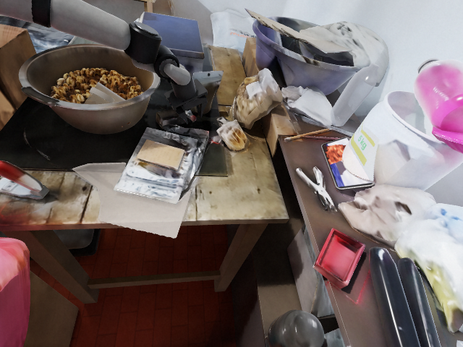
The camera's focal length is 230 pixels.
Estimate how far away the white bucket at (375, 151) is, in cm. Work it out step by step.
Real size ≈ 19.6 cm
Edges: (367, 115), (426, 189)
Size in the image = sqrt((426 - 367)^2 + (189 - 115)^2) = 95 px
Depth = focal length * real size / size in the image = 230 * 19.6 / 95 = 47.5 cm
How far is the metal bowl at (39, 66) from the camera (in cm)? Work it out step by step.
Real size ≈ 28.6 cm
Edges: (43, 51), (141, 117)
Size in the image = sqrt((141 - 43)^2 + (117 - 51)^2) = 118 px
Depth = focal length * real size / size in the image = 230 * 28.6 / 118 = 55.7 cm
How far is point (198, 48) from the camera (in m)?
0.818
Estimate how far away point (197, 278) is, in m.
1.036
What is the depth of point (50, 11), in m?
0.381
